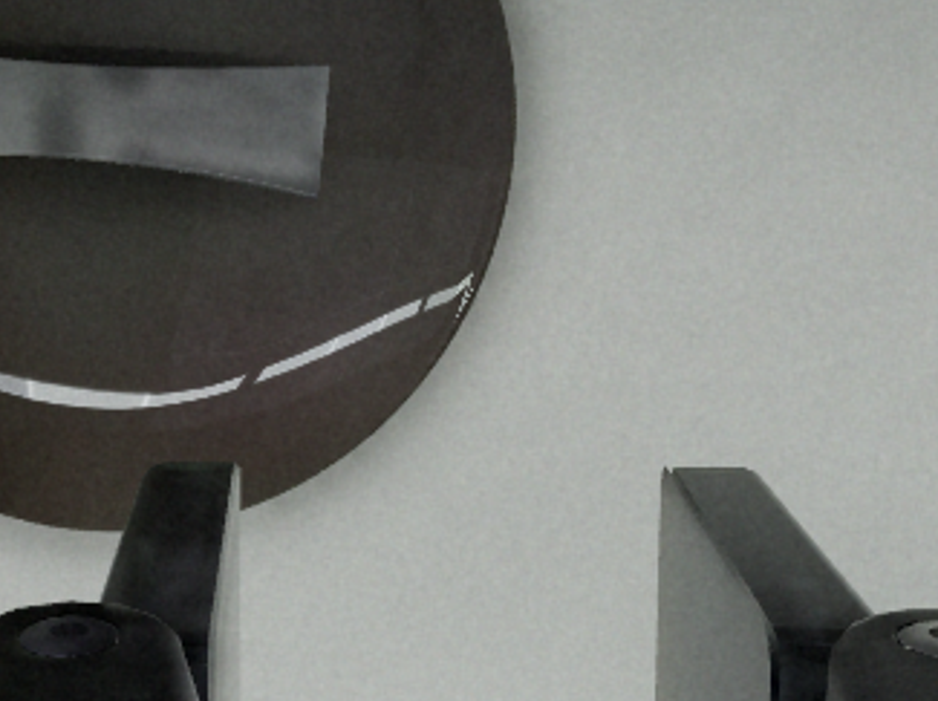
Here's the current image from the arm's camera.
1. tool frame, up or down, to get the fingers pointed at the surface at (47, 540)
Move down.
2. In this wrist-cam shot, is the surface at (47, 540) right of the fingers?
nope
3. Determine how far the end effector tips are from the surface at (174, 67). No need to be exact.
Looks like 12 centimetres.
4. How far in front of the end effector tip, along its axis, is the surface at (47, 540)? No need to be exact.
13 centimetres in the pointing direction.
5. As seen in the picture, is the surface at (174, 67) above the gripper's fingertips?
Yep.
